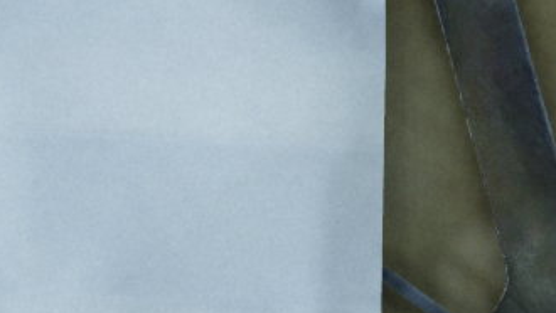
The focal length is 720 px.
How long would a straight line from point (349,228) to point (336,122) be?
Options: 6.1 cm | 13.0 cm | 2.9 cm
2.9 cm
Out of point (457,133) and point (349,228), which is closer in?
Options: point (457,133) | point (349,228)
point (349,228)
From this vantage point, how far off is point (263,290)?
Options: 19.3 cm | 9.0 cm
19.3 cm
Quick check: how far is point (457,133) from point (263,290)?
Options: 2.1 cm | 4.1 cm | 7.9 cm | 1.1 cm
7.9 cm
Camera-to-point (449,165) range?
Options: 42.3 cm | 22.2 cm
22.2 cm
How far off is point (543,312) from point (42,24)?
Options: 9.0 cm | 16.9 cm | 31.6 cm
16.9 cm
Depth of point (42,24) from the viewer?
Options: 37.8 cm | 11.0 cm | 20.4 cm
20.4 cm
